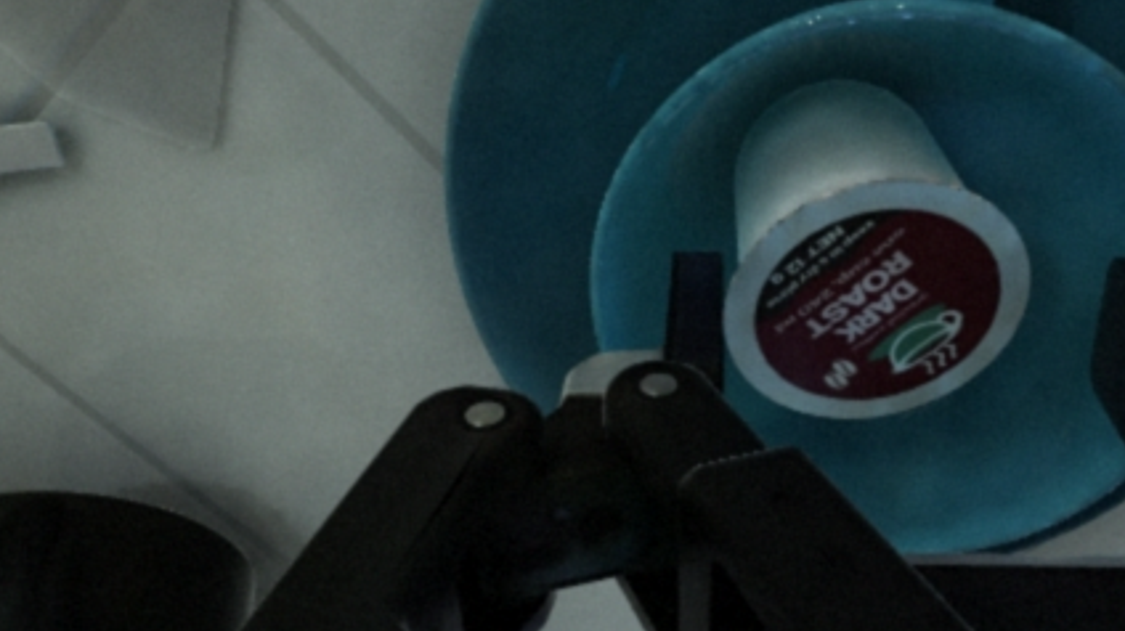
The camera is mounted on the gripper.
object width the coffee pod located at <850, 176> (centimeters) = 4.7
